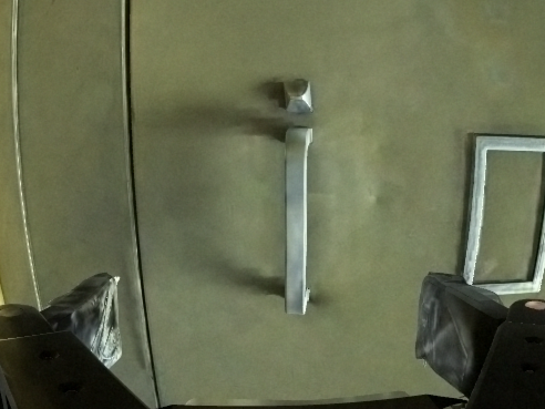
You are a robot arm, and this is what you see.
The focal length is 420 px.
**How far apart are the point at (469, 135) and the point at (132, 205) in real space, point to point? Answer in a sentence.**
The estimated distance from the point at (132, 205) to the point at (469, 135) is 188 mm.

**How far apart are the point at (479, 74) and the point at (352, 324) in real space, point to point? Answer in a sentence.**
The estimated distance from the point at (352, 324) to the point at (479, 74) is 151 mm.

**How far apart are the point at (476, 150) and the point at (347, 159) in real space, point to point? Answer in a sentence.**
The estimated distance from the point at (347, 159) to the point at (476, 150) is 68 mm.

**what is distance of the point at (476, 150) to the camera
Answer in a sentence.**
The estimated depth of the point at (476, 150) from the camera is 194 mm.

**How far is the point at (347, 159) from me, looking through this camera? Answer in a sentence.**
Measured from the camera, the point at (347, 159) is 207 mm away.

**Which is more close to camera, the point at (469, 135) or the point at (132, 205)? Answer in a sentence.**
Between the point at (469, 135) and the point at (132, 205), the lens is nearest to the point at (469, 135).

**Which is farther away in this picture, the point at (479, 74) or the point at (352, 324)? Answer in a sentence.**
Of the point at (479, 74) and the point at (352, 324), the camera is farther from the point at (352, 324).

